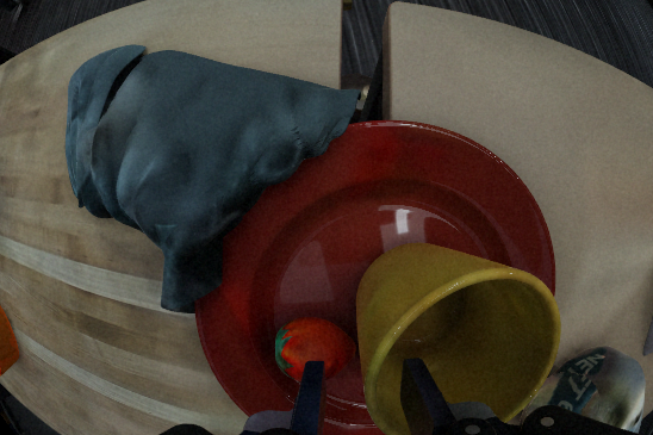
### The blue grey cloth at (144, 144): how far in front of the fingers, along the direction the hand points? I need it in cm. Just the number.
5.4

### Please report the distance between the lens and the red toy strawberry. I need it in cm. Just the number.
14.6

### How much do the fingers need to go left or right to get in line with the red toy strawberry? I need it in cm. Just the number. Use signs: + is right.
-1.0

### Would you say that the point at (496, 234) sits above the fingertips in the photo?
yes

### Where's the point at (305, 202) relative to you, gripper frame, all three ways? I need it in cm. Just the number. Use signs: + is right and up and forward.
[-3.0, +6.6, +8.1]

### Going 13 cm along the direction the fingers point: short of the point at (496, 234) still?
no

